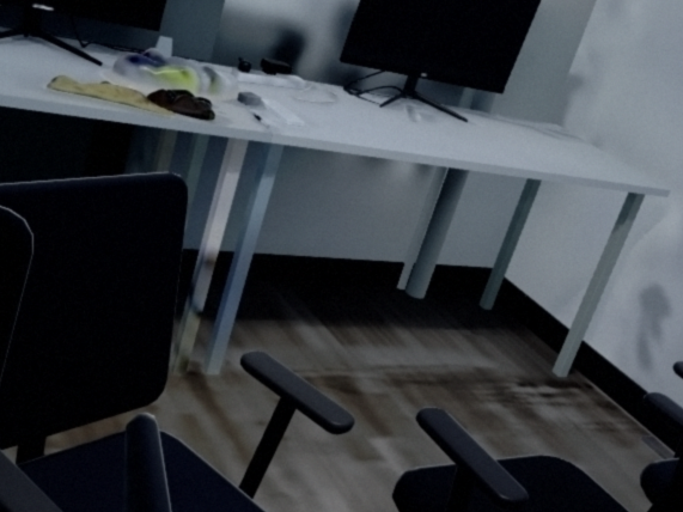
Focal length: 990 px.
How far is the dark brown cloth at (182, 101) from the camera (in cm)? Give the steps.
Actual size: about 15.6 cm
Edges: (150, 93), (212, 110)
Apparent size = sqrt((212 - 150)^2 + (110 - 93)^2) = 64 px
Depth = focal length * actual size / apparent size = 990 * 15.6 / 64 = 241.3 cm
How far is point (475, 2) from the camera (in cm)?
311.8
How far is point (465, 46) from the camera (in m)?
3.188
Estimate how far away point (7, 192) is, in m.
1.459
